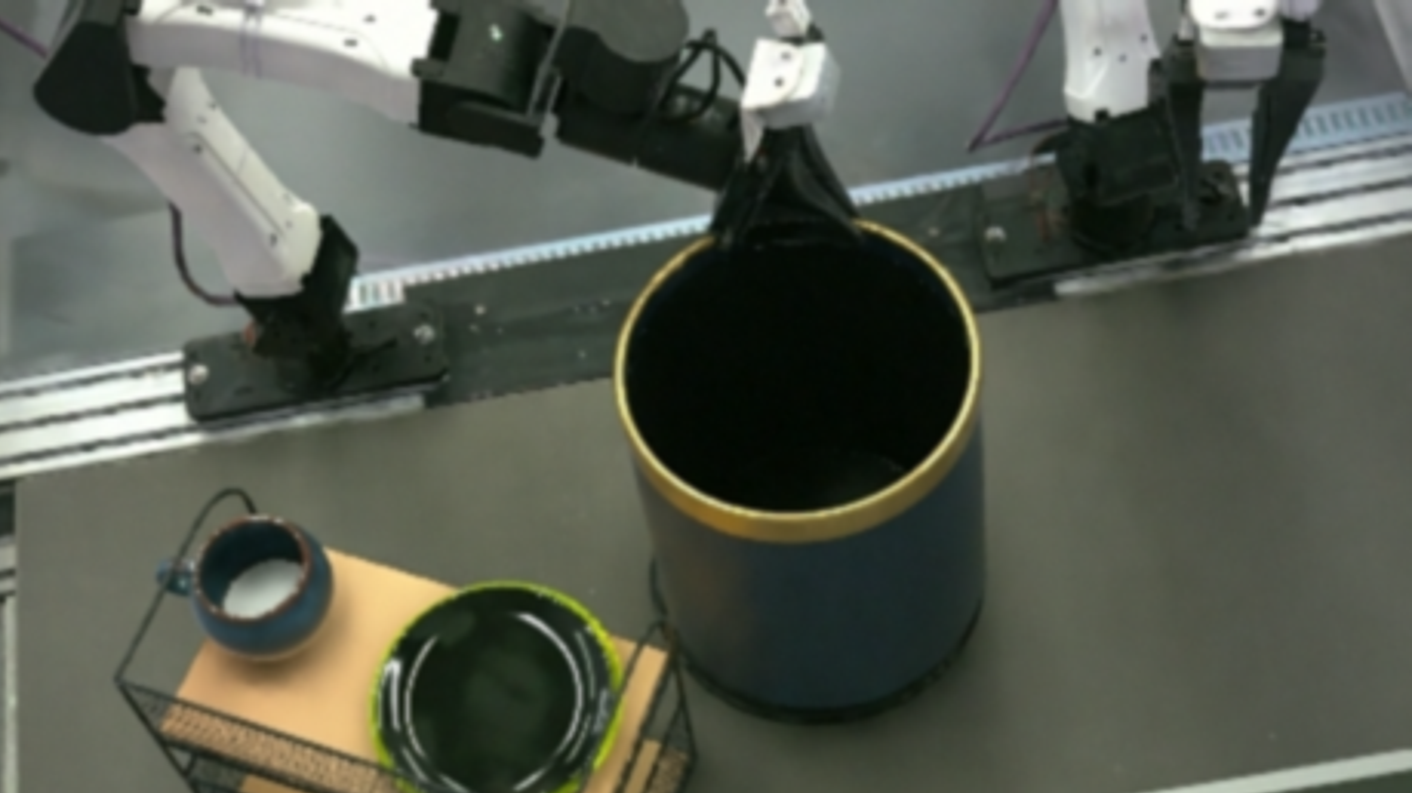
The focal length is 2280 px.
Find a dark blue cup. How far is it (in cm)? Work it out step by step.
Location: (244, 582)
Endpoints: (212, 533), (312, 642)
Size in pixels = √((312 − 212)² + (642 − 533)²) = 148 px
Physical size ≈ 9.3 cm
Depth = focal length × physical size / size in pixels = 2280 × 9.3 / 148 = 143.3 cm
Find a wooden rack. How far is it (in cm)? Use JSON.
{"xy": [324, 686], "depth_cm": 143.2}
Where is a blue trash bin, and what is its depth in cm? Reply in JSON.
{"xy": [727, 570], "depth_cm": 140.3}
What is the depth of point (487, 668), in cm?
141.2
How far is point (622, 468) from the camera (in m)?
1.686
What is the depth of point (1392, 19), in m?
1.808
